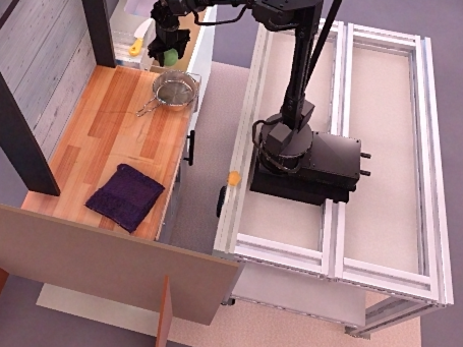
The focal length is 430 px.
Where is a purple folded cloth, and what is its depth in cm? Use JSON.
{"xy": [122, 208], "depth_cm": 80.9}
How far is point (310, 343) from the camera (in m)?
1.180
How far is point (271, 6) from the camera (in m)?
0.573
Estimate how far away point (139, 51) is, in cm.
98.7
